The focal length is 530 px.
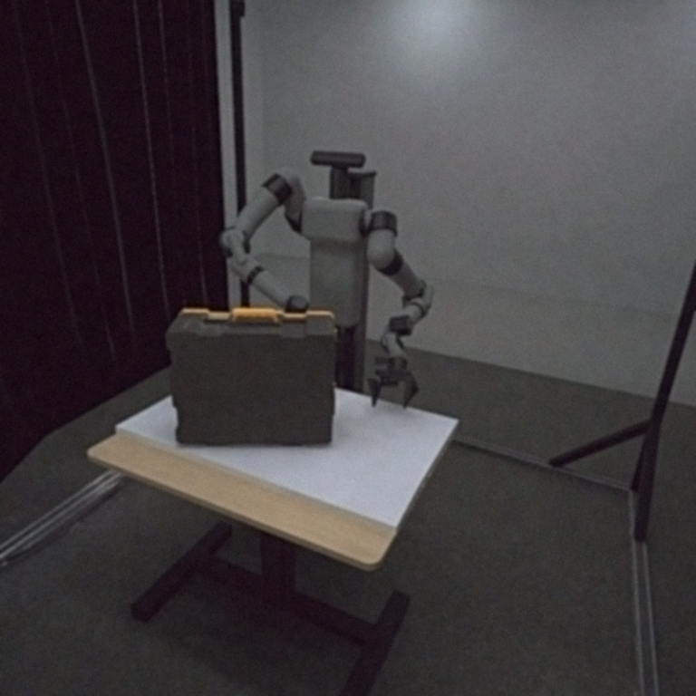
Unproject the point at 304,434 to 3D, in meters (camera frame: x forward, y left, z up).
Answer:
(1.346, 0.111, -0.218)

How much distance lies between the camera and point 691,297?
184.5 cm

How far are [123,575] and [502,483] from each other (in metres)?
1.474

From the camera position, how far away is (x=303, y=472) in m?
1.263

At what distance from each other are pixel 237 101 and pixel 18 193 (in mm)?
1014

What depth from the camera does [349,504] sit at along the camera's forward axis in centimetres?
116.3

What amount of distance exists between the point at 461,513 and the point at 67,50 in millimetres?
2484

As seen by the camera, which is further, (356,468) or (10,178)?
(10,178)

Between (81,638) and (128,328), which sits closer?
(81,638)

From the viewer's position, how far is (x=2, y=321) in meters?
2.138

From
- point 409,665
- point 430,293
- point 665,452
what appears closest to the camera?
point 409,665

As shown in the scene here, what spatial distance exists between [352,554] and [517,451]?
1610 millimetres

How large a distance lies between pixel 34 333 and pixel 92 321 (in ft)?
1.027

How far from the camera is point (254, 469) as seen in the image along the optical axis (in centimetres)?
126.6

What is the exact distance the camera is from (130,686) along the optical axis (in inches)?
54.16

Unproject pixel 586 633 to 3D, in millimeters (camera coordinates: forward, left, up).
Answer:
(1578, -706, -842)

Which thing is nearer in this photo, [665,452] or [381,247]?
[381,247]

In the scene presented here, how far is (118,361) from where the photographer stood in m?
2.796

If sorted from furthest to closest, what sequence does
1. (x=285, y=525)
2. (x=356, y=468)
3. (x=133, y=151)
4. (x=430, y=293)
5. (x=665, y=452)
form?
(x=133, y=151), (x=665, y=452), (x=430, y=293), (x=356, y=468), (x=285, y=525)

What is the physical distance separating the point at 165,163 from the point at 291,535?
2404 mm

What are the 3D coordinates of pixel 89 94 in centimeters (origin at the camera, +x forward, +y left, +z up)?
(232.7, 112.8, 110.4)

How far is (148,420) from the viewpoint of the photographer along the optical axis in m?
1.455

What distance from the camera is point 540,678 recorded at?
144.0 cm
